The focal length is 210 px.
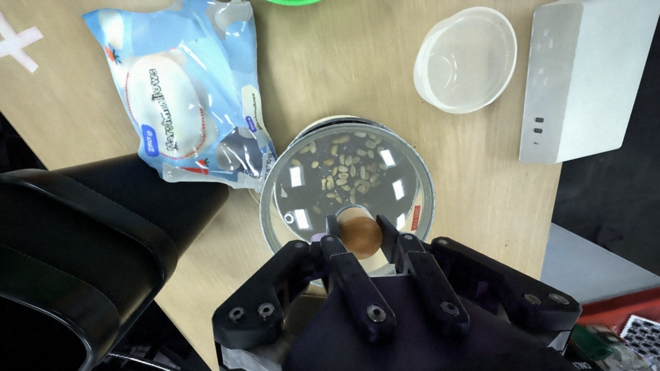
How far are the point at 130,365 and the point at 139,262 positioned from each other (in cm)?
160.0

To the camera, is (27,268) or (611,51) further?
(611,51)

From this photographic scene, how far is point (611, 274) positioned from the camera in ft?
2.821

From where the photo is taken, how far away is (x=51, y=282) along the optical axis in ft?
0.341

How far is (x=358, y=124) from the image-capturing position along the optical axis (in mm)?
176

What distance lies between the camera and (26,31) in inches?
9.03

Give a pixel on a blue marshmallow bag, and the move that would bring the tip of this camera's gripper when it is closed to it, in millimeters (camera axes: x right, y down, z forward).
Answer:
(160, 86), offset (-177, -123, 19)

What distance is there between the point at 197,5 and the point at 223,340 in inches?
10.64

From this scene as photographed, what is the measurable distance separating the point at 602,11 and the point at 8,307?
0.635 metres

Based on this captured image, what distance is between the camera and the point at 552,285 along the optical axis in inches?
34.89

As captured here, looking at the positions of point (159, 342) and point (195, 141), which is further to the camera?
point (159, 342)

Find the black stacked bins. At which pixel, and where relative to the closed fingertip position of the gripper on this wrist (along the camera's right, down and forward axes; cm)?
[168, 213], offset (-16.3, -0.8, 1.1)

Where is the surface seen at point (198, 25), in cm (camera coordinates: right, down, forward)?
(-12.1, -14.7, 19.0)

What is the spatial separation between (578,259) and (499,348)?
1.445 m

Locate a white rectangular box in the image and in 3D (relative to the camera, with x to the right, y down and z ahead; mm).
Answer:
[587,40], at (257, -145, 206)

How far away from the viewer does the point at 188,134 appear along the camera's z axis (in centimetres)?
19.7

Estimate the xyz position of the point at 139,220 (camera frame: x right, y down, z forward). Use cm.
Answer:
(-14.2, 2.6, 15.4)

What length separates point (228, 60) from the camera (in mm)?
202

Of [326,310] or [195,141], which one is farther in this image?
[195,141]

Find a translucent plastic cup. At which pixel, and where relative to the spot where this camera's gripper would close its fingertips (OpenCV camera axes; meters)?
(471,50), offset (0.141, -0.187, 0.066)

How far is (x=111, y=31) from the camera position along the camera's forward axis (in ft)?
0.626
